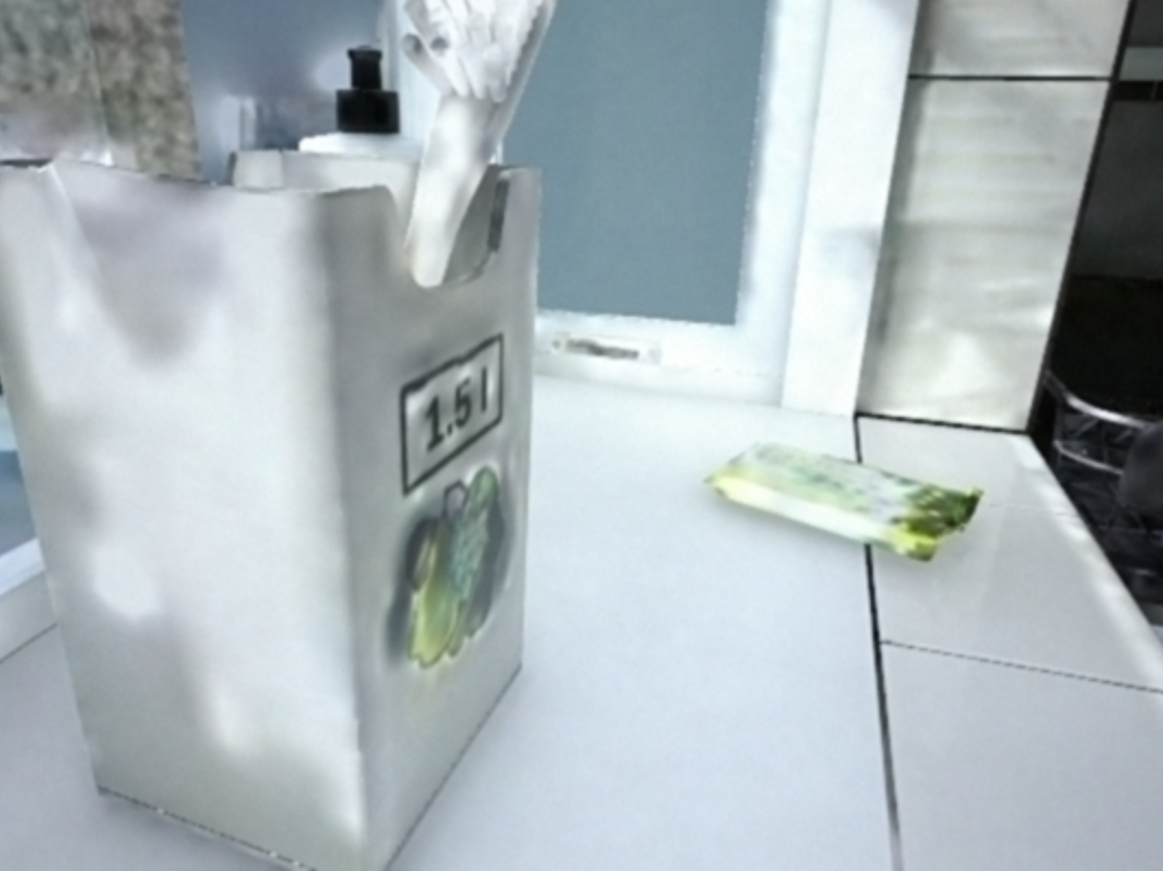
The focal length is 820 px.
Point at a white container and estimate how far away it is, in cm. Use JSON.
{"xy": [265, 402], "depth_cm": 16.6}
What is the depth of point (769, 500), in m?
0.424
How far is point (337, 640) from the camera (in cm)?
18.2
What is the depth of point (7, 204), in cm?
17.1
